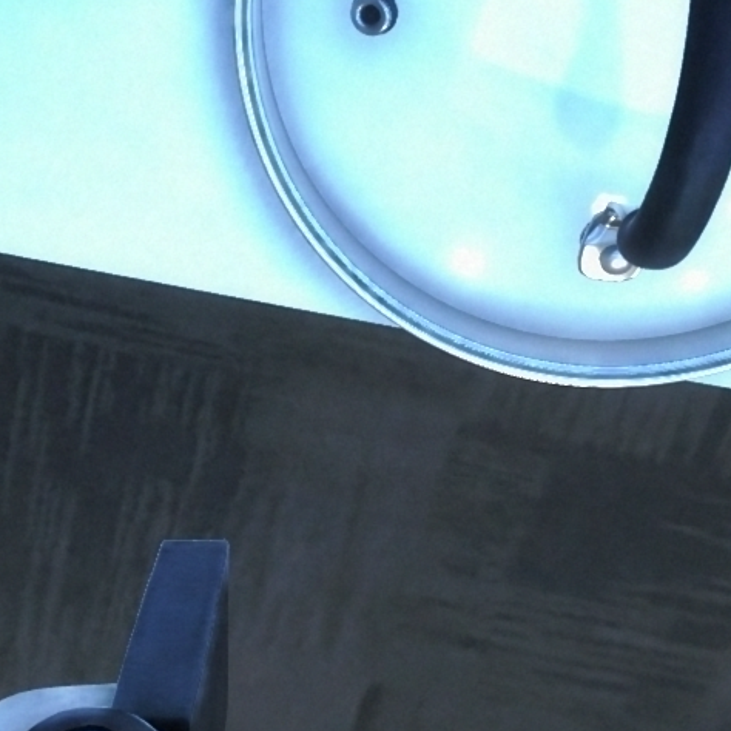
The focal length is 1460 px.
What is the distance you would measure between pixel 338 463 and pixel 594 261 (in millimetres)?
819

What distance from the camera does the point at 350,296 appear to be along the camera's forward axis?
0.339 meters

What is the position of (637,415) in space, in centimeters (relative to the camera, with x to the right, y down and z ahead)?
(20.4, 3.8, 109.4)

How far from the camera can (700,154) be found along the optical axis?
0.246m

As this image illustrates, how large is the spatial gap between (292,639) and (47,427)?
0.272 meters

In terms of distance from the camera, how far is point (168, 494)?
3.704ft

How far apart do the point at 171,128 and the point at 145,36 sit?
2.1 centimetres

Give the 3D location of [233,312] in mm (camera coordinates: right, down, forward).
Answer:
(-94, -38, 1048)

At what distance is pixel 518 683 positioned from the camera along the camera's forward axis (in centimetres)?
123.0

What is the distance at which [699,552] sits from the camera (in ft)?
3.808

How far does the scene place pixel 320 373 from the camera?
1075 mm

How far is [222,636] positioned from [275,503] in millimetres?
986

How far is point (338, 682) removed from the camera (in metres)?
1.228

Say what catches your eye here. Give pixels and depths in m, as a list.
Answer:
- clear glass pot lid (651,114): 0.286 m

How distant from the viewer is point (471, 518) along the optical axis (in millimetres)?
1142
